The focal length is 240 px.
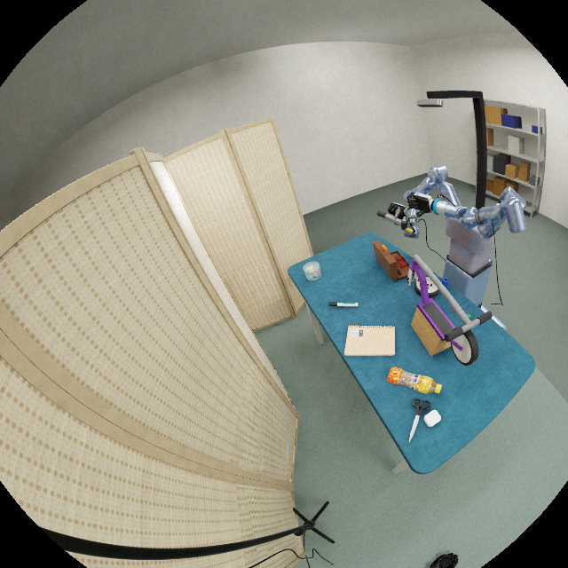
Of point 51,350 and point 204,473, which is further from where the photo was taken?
point 204,473

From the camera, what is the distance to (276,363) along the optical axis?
1953 millimetres

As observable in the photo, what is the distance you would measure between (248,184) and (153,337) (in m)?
1.313

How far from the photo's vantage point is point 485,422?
0.506 metres

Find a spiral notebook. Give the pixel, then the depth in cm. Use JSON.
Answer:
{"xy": [358, 345], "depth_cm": 94.2}

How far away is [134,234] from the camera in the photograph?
47.0cm

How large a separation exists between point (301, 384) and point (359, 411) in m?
0.505

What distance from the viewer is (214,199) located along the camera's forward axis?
1510 millimetres

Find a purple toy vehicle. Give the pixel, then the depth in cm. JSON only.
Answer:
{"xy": [437, 332], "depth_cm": 73.5}

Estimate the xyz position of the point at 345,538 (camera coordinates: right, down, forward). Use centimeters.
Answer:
(35.4, 146.0, 76.6)

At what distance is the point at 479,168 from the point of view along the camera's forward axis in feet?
2.467

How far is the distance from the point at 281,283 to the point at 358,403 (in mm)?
1143

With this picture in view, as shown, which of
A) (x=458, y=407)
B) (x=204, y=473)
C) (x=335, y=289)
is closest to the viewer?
(x=204, y=473)

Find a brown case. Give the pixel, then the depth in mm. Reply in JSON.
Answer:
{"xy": [390, 265], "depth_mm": 1104}

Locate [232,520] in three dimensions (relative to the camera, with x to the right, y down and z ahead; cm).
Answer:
(-16.1, 74.8, 47.4)

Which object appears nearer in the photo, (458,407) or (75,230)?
(75,230)

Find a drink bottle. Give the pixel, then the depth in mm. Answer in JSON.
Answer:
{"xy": [425, 384], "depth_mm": 667}

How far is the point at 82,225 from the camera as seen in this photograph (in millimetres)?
332

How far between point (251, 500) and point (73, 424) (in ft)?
2.491

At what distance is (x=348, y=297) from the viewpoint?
3.898 ft

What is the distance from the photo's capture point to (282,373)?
1.860m
